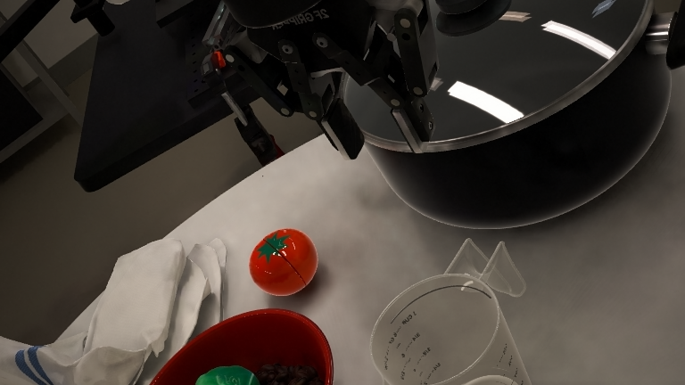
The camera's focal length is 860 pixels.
Question: Work out how far the toy tomato at (275,267) is from the camera's viewpoint. Roughly is fine. Tell me briefly.
Answer: Roughly 0.69 metres.

Question: What depth would a depth sensor at the camera report for the clear plastic measuring cup at (470,326)? Roughly is fine. Answer in a sentence.
Answer: It's about 0.55 metres away.

Question: Which has the lower depth value, the surface at (239,253) or the surface at (682,200)? Tell me briefly.
Answer: The surface at (682,200), I think.

Question: The surface at (175,135) or the surface at (601,363), farther from camera? Answer in a sentence.
Answer: It would be the surface at (175,135).

Question: Compute the depth of the surface at (60,358) in camera coordinates. Roughly is fine. Tell me briefly.
Answer: 0.70 metres or so.

